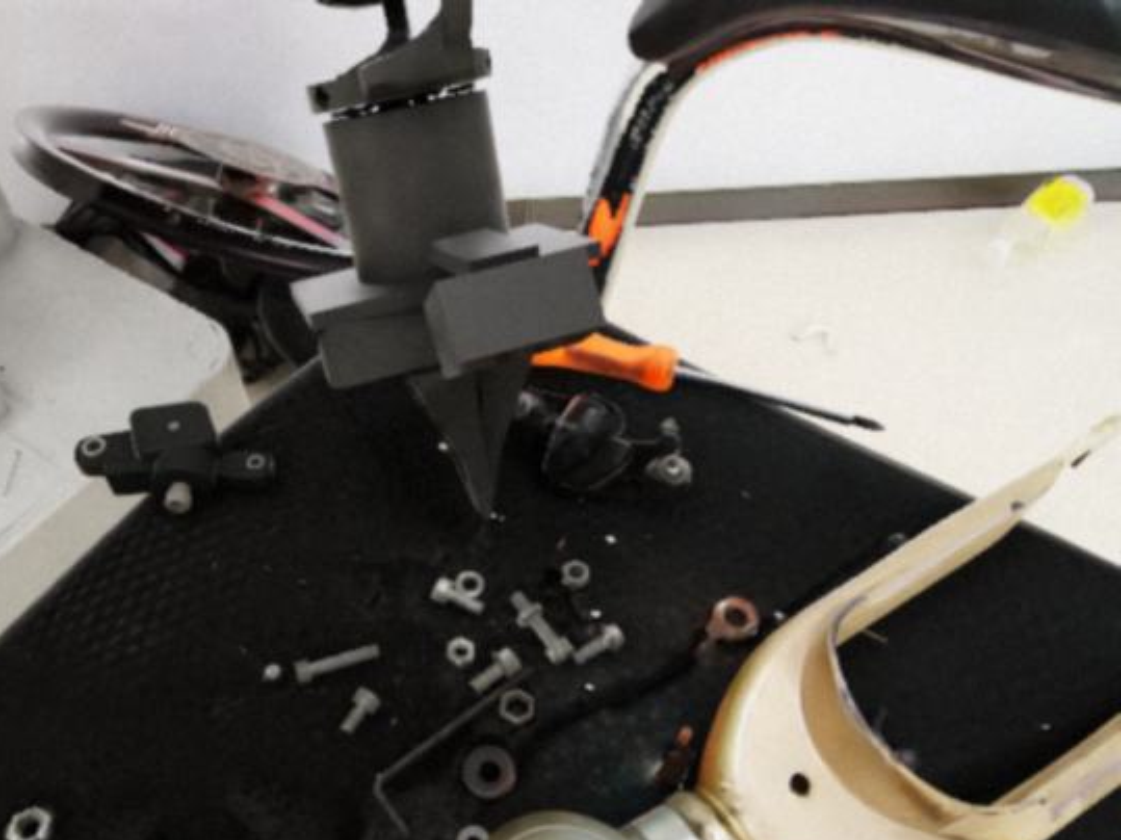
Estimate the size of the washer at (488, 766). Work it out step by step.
Physical size ≈ 1.9 cm
Edge pixels: (488, 746), (488, 800)
Apparent size = 800 - 746 = 54 px
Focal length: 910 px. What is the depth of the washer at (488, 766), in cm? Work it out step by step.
Distance = focal length * physical size / apparent size = 910 * 1.9 / 54 = 32.0 cm
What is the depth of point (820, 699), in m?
0.287
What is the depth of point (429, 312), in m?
0.255
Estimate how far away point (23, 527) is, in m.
0.669
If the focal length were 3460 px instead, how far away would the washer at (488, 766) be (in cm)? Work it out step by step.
Distance = focal length * physical size / apparent size = 3460 * 1.9 / 54 = 121.7 cm
